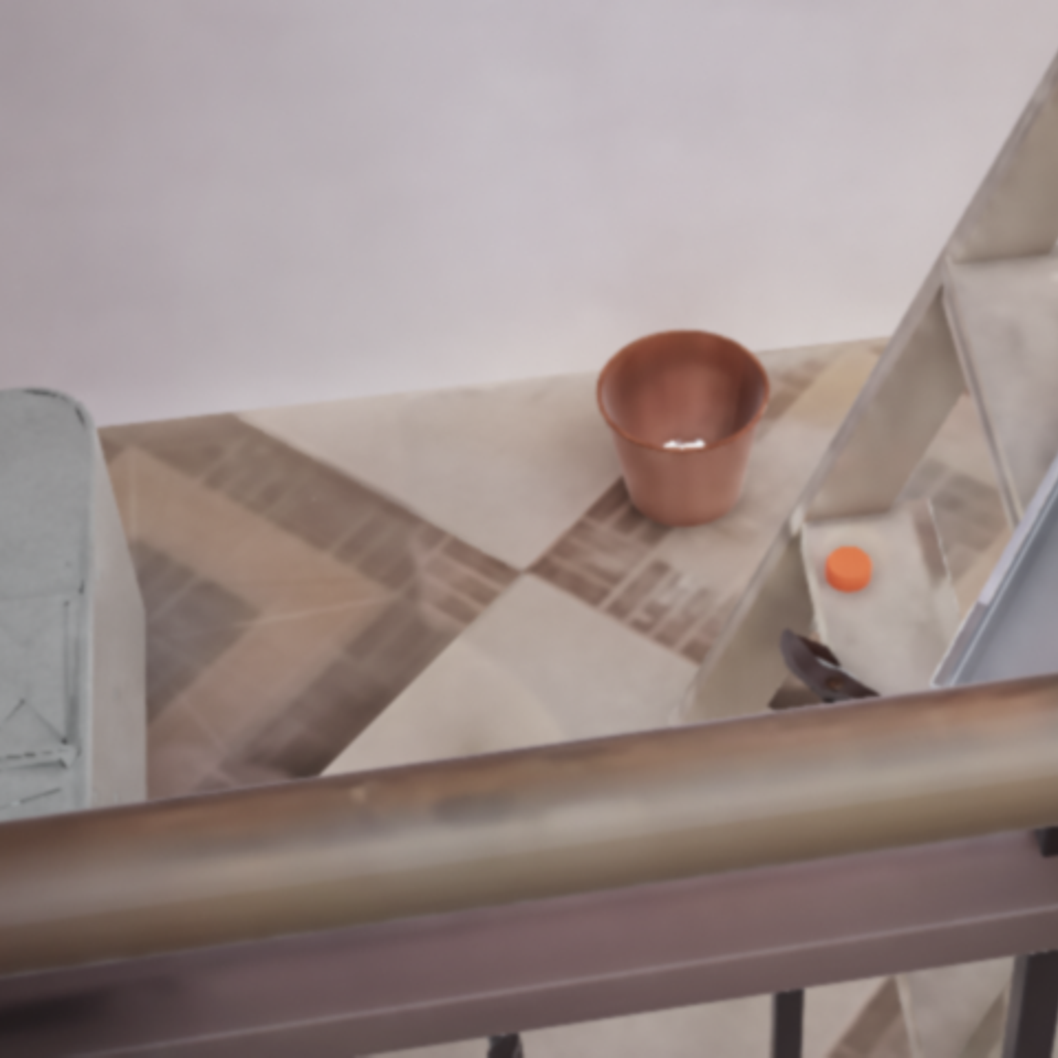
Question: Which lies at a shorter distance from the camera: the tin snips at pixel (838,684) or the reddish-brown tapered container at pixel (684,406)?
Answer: the tin snips

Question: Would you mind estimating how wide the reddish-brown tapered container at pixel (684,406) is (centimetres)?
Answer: about 11 centimetres

